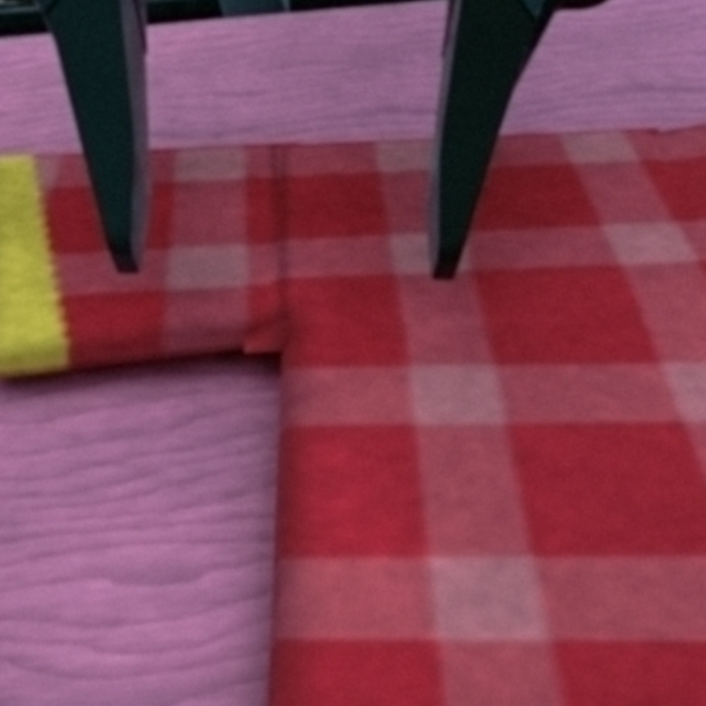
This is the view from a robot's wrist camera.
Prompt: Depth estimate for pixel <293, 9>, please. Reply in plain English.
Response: Depth: 52.9 cm.

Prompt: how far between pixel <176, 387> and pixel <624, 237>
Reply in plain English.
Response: I'd say 8.6 cm.

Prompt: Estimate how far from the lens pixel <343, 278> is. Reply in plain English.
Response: Somewhere near 19.2 cm.

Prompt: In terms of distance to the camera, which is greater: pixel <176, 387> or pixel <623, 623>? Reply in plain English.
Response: Pixel <176, 387> is further away.

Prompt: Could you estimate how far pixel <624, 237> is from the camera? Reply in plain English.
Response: The depth is 20.2 cm.

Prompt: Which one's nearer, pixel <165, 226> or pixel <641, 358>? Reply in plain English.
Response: Pixel <641, 358>, by the look of it.

